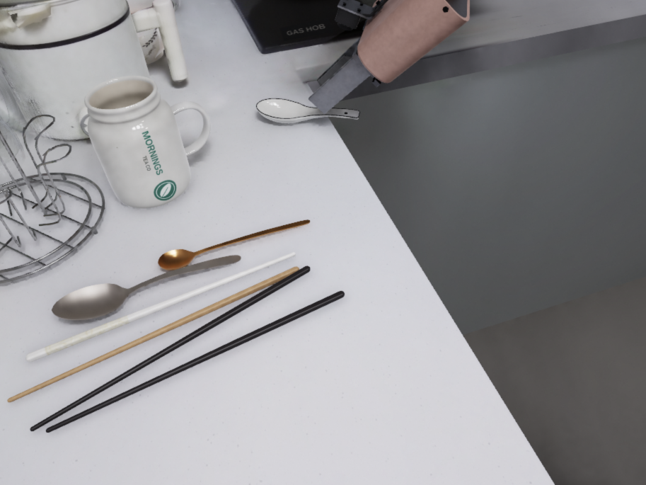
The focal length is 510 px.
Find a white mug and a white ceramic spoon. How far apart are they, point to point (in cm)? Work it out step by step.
White mug: pixel (151, 144), depth ≈ 47.4 cm
White ceramic spoon: pixel (278, 110), depth ≈ 64.0 cm
Offset in the image plane ≈ 12.3 cm
Depth offset = 64.0 − 47.4 = 16.6 cm
Total distance = √(offset in the image plane² + depth offset²) = √(12.3² + 16.6²) = 20.7 cm
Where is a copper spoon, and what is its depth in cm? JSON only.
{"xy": [170, 262], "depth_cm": 45.9}
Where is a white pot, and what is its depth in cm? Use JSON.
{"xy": [107, 2], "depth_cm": 55.6}
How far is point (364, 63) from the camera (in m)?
0.483
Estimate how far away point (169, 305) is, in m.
0.423
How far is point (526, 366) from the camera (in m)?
1.263
